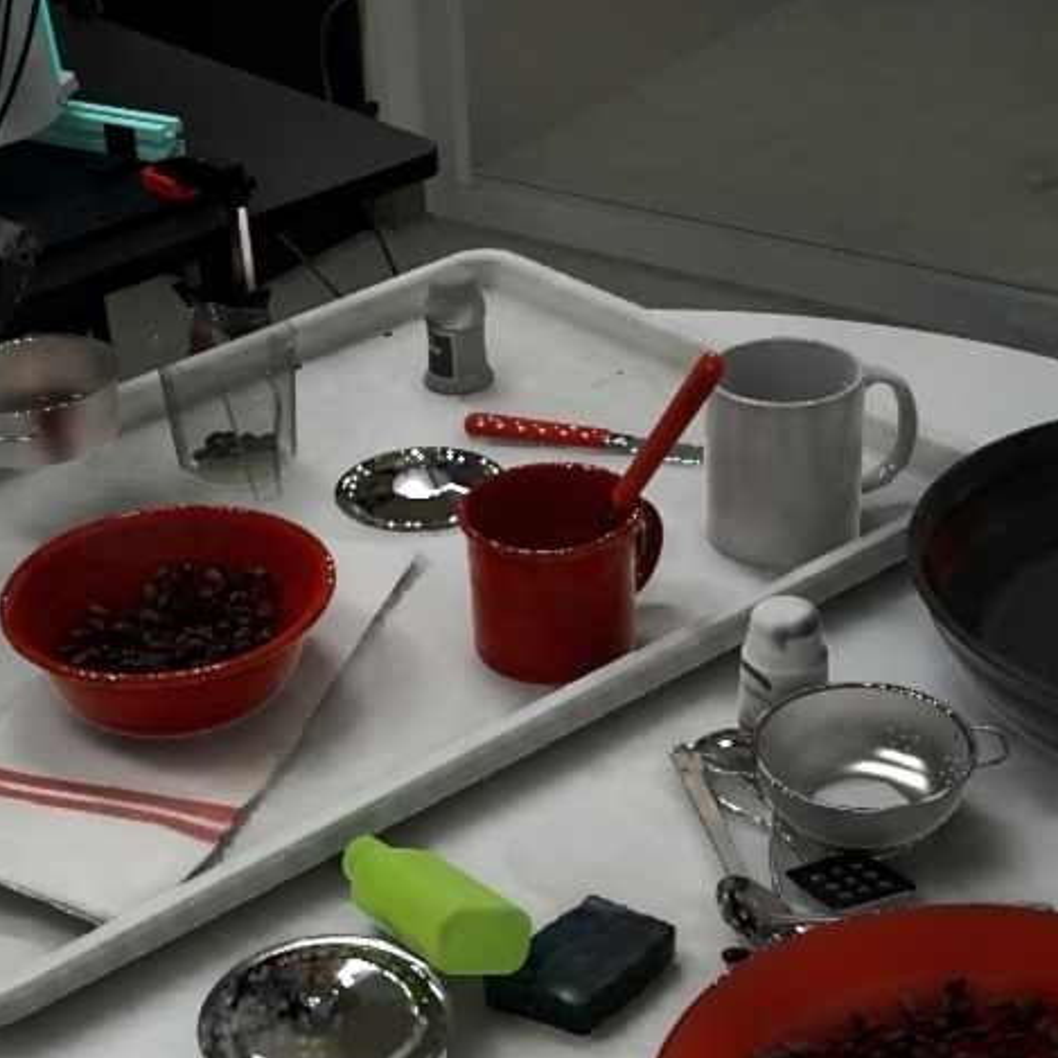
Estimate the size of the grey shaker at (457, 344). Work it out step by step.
True size ≈ 7.8 cm
Endpoints: (457, 266), (457, 396)
Size in pixels = 396 − 266 = 130 px
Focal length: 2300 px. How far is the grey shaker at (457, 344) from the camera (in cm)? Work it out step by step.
Distance = focal length × true size ÷ size in pixels = 2300 × 7.8 ÷ 130 = 138.0 cm
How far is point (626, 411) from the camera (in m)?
1.360
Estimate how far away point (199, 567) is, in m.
1.179
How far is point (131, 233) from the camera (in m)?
1.511
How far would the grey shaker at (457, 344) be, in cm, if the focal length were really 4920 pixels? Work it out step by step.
Distance = focal length × true size ÷ size in pixels = 4920 × 7.8 ÷ 130 = 295.2 cm
